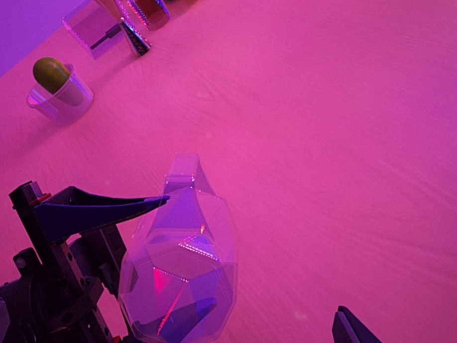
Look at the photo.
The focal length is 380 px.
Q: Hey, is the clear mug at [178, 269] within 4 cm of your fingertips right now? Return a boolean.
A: False
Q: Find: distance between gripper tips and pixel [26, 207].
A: 17.8 cm.
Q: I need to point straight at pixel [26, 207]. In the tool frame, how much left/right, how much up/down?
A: 10.7 cm to the left, then 4.5 cm down.
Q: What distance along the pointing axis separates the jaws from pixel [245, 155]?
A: 36.1 cm.
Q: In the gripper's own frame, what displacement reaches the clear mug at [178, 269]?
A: 0.4 cm to the left, then 5.1 cm down, then 8.2 cm forward.
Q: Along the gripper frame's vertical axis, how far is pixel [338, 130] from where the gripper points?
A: 6.2 cm down.
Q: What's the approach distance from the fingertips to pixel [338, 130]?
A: 33.3 cm.
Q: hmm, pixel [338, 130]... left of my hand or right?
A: Right.
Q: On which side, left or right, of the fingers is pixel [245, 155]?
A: Right.
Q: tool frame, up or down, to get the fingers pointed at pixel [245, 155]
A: Down.
